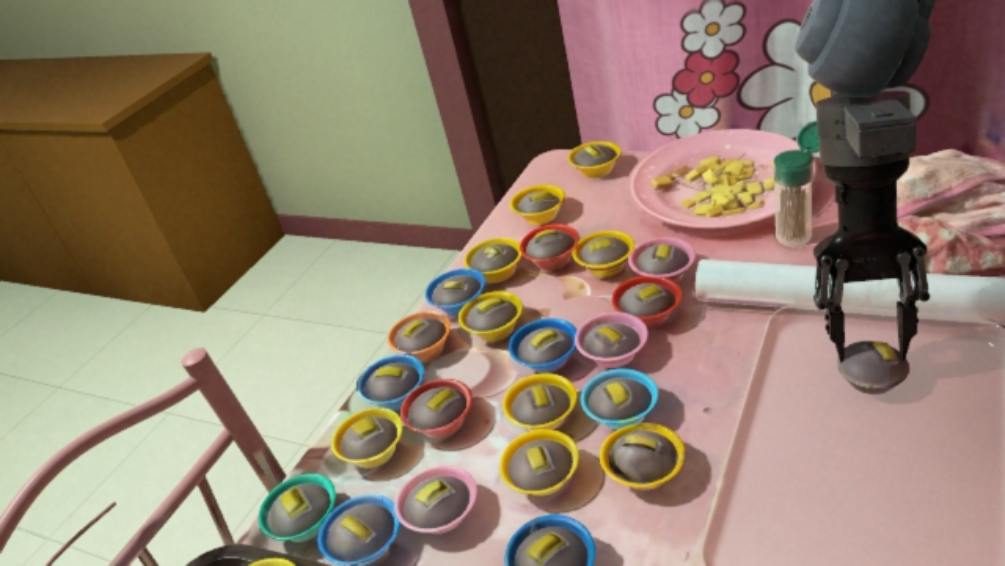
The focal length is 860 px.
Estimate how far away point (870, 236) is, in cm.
76.0
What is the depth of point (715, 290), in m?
0.94
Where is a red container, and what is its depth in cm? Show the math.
Position in the image: (551, 255)
Edge pixels: (520, 247), (574, 247)
Apparent size = 574 - 520 = 54 px
True size ≈ 7.0 cm
Distance from the camera = focal length · true size / apparent size = 860 · 7.0 / 54 = 111.5 cm
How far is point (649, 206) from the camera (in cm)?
111.5
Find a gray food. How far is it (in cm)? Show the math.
Position in the image: (652, 293)
Edge pixels: (620, 299), (674, 299)
Apparent size = 674 - 620 = 54 px
True size ≈ 6.0 cm
Distance from the camera = focal length · true size / apparent size = 860 · 6.0 / 54 = 95.6 cm
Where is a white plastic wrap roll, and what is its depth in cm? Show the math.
Position in the image: (763, 283)
Edge pixels: (754, 304), (756, 262)
Apparent size = √((756 - 754)² + (304 - 262)²) = 42 px
True size ≈ 4.5 cm
Distance from the camera = focal length · true size / apparent size = 860 · 4.5 / 42 = 92.1 cm
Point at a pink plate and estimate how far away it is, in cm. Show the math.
Position in the image: (707, 143)
Edge pixels: (628, 178), (771, 178)
Apparent size = 771 - 628 = 143 px
True size ≈ 18.7 cm
Distance from the camera = focal length · true size / apparent size = 860 · 18.7 / 143 = 112.5 cm
